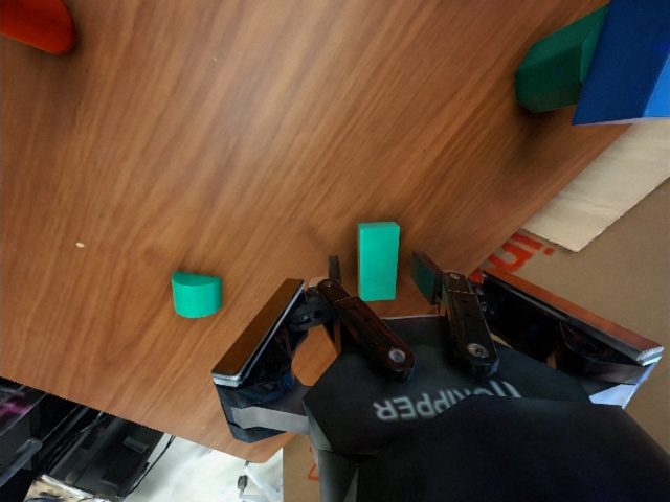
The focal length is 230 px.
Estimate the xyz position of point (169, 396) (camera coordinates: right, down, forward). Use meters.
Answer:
(-0.174, 0.154, 0.238)

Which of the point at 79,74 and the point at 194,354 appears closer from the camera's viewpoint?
the point at 79,74

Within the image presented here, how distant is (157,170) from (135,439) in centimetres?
118.1

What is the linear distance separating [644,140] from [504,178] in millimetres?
95

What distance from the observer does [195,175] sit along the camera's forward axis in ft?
0.508

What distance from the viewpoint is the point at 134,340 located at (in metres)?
0.208

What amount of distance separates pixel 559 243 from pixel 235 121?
24.2 cm

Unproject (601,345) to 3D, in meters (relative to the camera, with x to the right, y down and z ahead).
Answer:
(0.089, 0.032, 0.076)

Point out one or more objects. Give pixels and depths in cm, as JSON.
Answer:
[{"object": "black computer", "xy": [129, 439], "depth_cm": 82.3}, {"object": "flat green block", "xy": [375, 258], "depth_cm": 16.7}, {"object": "green half round block", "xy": [186, 294], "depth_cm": 16.9}]

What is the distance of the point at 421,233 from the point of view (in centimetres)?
17.7

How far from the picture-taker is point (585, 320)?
3.19 inches

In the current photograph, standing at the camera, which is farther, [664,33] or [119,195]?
[119,195]

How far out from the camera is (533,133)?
0.152 m

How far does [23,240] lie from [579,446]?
0.302 meters

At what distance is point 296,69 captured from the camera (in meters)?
0.134

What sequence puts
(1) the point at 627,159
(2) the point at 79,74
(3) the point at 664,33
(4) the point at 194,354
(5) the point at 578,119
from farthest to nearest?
(4) the point at 194,354 > (1) the point at 627,159 > (2) the point at 79,74 > (5) the point at 578,119 > (3) the point at 664,33

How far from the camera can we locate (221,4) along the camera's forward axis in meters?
0.122

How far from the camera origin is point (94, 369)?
220mm
